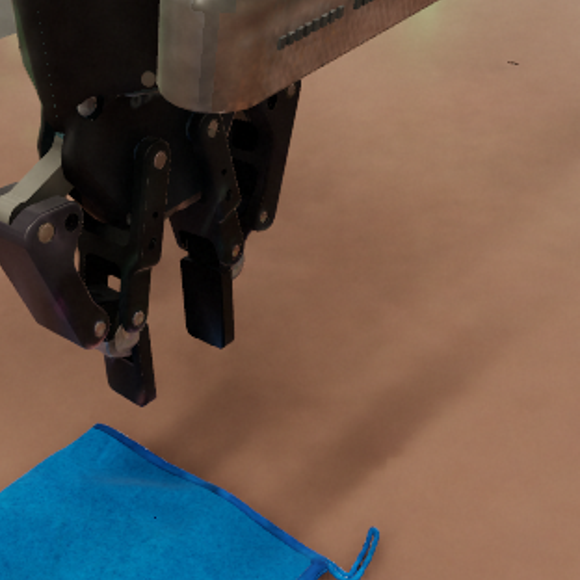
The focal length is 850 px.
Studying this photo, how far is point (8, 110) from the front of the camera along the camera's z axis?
2.698 ft

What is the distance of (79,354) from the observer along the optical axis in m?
0.497

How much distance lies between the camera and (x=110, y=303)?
0.977 ft

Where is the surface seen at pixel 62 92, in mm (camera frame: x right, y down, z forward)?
(-68, -58, 257)

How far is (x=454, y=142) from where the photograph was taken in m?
0.733

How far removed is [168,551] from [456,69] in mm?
617

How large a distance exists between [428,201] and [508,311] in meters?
0.140

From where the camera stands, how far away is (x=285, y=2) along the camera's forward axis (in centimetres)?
19.0

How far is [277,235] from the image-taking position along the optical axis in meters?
0.614

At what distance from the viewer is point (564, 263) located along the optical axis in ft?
1.902

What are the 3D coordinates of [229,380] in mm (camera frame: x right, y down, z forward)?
(-34, 51, 478)

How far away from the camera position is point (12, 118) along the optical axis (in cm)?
80.6

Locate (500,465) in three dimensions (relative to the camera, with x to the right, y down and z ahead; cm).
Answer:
(9.8, 8.6, 42.5)

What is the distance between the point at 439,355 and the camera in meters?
0.498
